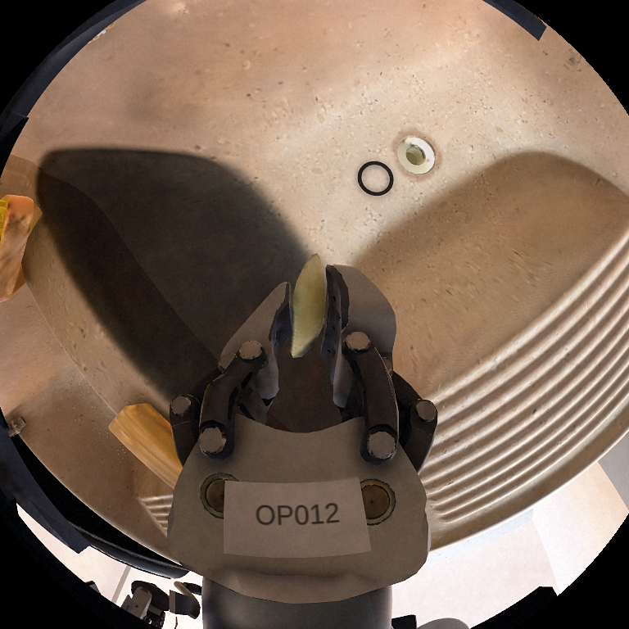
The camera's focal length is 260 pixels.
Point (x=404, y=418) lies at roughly 0.079 m from the camera.
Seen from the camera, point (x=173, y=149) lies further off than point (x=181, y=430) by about 0.110 m.
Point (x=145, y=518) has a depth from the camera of 0.405 m.
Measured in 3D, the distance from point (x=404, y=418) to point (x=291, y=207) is 0.295 m.
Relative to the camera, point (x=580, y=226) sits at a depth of 0.191 m.
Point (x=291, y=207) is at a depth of 0.310 m.
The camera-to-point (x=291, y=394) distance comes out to 0.206 m.
